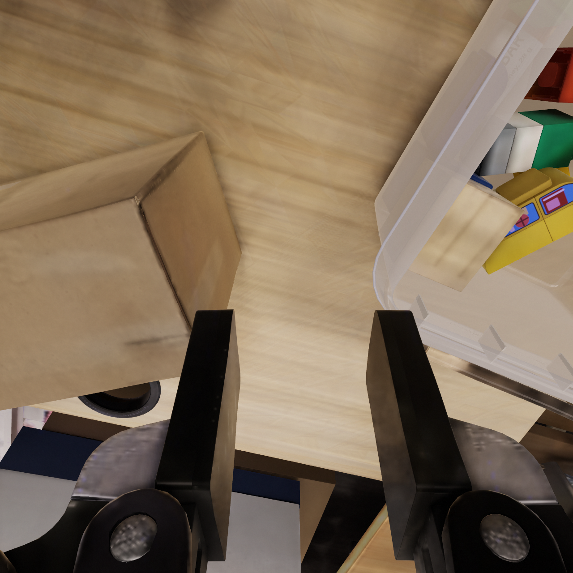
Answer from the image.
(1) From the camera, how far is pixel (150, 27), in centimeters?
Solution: 30.9 centimeters
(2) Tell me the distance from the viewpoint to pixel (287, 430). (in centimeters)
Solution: 50.4 centimeters
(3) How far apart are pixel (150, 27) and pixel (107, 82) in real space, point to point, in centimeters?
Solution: 5.0 centimeters
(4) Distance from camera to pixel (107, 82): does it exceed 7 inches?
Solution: Yes
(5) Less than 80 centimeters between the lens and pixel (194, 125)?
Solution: Yes
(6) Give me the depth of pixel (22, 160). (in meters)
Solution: 0.356 meters
